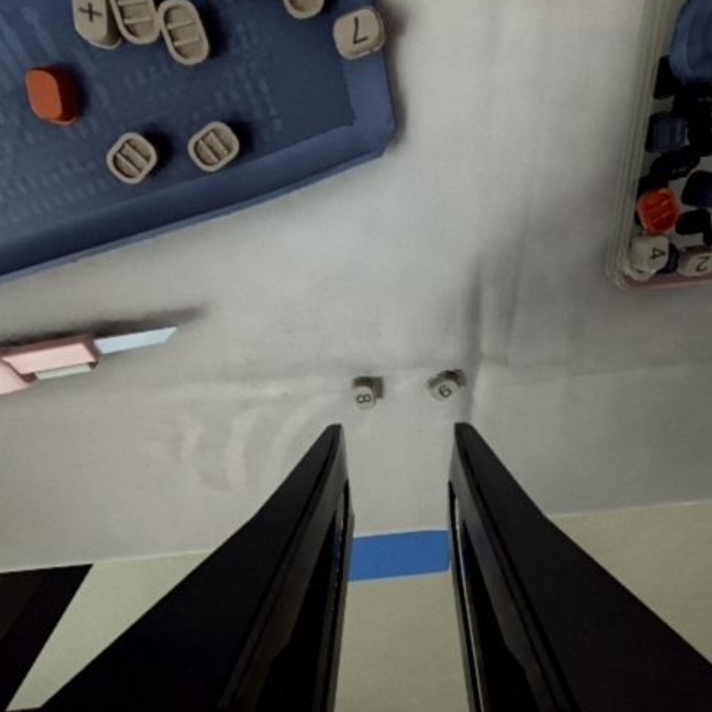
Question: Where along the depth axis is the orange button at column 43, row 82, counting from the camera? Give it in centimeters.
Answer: Roughly 8.8cm.

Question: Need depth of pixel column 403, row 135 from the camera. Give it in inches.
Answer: The depth is 3.8in.

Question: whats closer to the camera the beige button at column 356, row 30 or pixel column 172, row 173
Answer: That's the beige button at column 356, row 30.

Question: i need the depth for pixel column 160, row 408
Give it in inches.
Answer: It's roughly 5.6in from the lens.

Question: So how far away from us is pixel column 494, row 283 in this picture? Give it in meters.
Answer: Maybe 0.117m.

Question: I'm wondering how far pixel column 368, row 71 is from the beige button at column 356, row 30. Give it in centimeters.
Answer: Best guess: 0.9cm.

